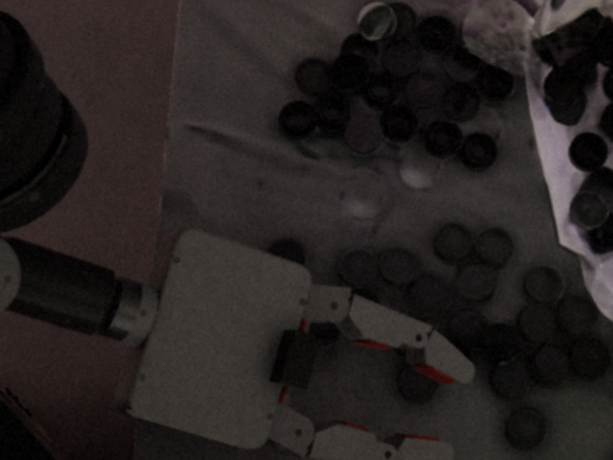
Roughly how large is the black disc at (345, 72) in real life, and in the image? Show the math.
True span ≈ 3.5 cm
Edge pixels: (329, 72), (370, 72)
Span in pixels = 370 − 329 = 41 px
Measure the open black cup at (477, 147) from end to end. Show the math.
True span ≈ 3.6 cm
Edge pixels: (477, 131), (477, 171)
Span in pixels = 171 − 131 = 40 px
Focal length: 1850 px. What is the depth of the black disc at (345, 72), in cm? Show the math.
Distance from the camera = focal length × true span / span in pixels = 1850 × 3.5 / 41 = 157.9 cm
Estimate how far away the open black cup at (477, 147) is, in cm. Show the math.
Distance from the camera = focal length × true span / span in pixels = 1850 × 3.6 / 40 = 166.5 cm
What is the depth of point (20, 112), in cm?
96.5
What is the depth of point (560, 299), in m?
1.57
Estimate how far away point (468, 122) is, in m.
1.62
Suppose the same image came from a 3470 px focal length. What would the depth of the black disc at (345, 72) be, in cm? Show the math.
Distance from the camera = focal length × true span / span in pixels = 3470 × 3.5 / 41 = 296.2 cm
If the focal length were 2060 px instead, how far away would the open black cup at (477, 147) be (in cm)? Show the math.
Distance from the camera = focal length × true span / span in pixels = 2060 × 3.6 / 40 = 185.4 cm
